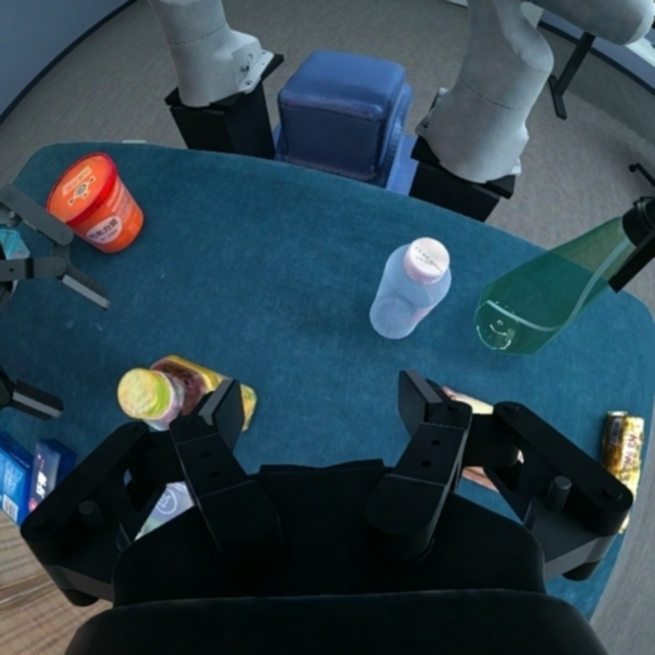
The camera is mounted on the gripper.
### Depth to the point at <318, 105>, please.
487 mm.

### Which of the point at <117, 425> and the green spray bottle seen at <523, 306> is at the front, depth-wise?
The green spray bottle seen at <523, 306>.

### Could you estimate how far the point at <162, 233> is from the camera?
438 mm.

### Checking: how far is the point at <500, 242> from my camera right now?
427 mm.

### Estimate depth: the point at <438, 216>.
438 mm.

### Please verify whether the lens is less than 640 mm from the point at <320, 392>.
Yes.

